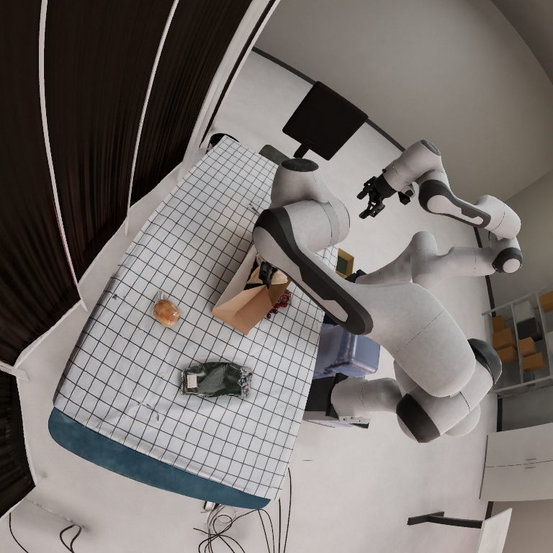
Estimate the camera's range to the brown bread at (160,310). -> 75.3 cm or so.
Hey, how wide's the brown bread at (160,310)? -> 8.8 cm or so.
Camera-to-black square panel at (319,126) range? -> Roughly 164.7 cm.
